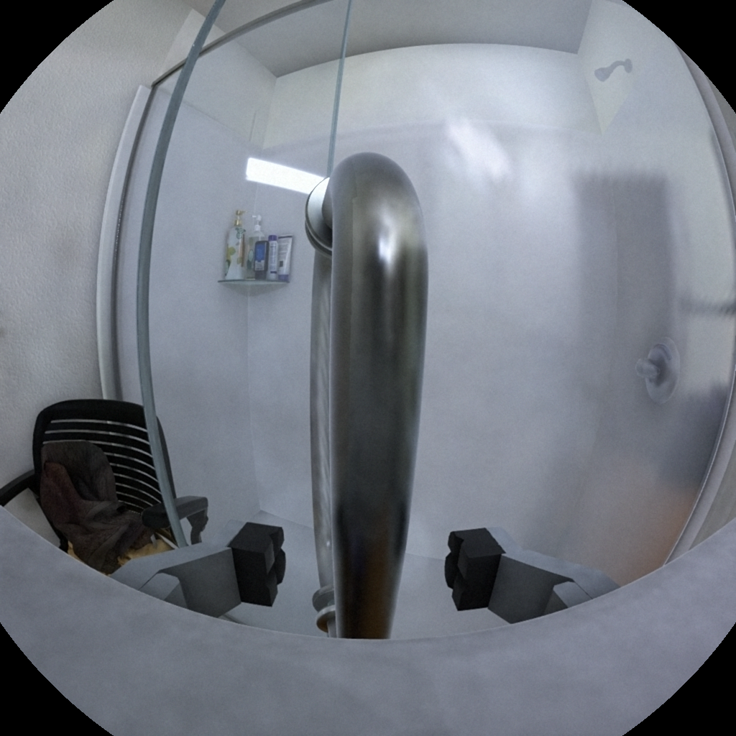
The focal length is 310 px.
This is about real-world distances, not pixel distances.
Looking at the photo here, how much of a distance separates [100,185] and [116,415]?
684mm

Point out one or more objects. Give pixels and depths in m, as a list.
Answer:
- dark cloth [81,507]: 0.416 m
- black chair [126,408]: 0.561 m

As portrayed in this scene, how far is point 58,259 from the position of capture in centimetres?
49.4

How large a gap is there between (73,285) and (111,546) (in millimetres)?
687

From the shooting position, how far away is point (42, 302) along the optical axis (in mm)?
471

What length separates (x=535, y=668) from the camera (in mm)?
18

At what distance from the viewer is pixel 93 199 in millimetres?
547

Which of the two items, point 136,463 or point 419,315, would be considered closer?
point 419,315

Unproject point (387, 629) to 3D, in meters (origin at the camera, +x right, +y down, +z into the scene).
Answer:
(0.006, 0.077, 0.067)

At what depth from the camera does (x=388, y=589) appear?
62 mm

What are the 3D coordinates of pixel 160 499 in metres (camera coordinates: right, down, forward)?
(-0.448, 0.285, 0.519)

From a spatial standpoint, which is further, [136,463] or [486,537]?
[136,463]

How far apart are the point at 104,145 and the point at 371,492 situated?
1148 millimetres

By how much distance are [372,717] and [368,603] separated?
0.053 m

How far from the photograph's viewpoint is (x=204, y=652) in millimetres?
20

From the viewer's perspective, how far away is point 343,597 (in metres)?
0.064

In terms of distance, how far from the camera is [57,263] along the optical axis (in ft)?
1.616

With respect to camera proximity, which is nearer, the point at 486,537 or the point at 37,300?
the point at 486,537
